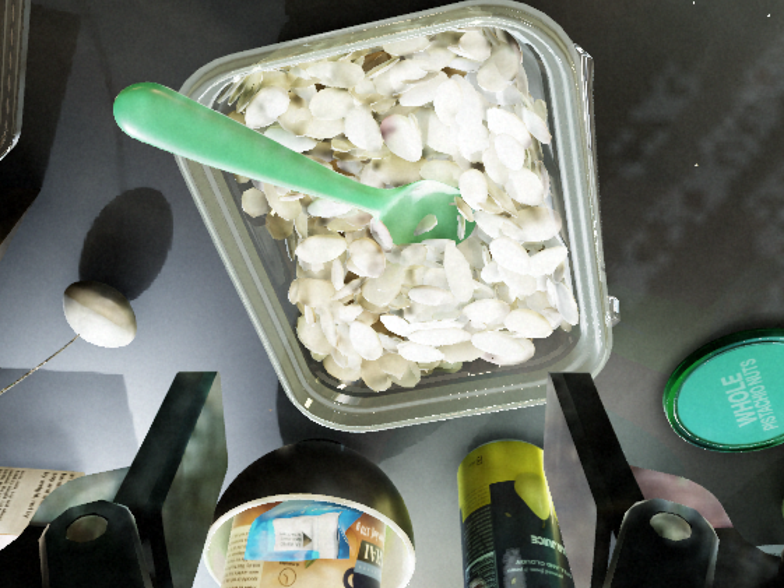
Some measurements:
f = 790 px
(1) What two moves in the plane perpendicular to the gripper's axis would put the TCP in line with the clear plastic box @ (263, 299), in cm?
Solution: left: 5.3, down: 5.7
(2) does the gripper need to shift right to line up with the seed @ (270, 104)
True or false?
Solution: False.
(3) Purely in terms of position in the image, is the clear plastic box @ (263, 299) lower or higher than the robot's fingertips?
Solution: Higher.
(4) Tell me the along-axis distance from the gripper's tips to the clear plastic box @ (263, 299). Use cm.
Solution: 16.1
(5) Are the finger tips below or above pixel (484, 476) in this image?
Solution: Above.
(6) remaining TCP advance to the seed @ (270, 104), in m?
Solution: 0.157
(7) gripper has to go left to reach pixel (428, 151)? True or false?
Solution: False.
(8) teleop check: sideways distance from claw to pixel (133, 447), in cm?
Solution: left: 15.6
